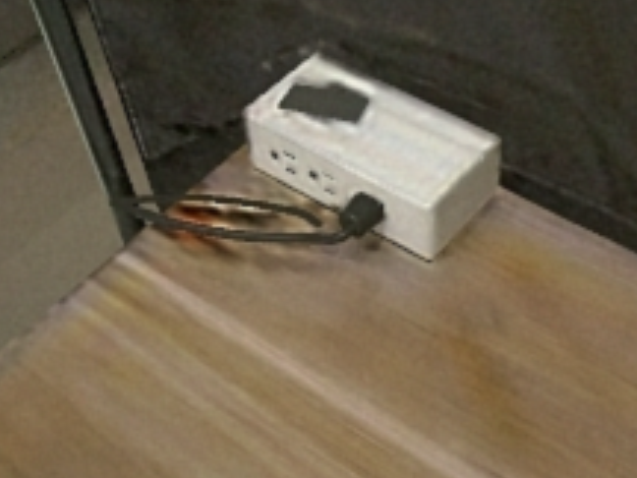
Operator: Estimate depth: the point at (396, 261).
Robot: 67.7 cm.
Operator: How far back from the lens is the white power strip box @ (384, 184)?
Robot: 65.2 cm.
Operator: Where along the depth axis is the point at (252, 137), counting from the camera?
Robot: 70.9 cm.
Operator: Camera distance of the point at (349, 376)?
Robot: 62.9 cm.
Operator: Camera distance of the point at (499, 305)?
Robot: 64.9 cm.
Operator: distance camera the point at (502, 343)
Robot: 63.2 cm.
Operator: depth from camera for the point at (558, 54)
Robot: 62.8 cm.
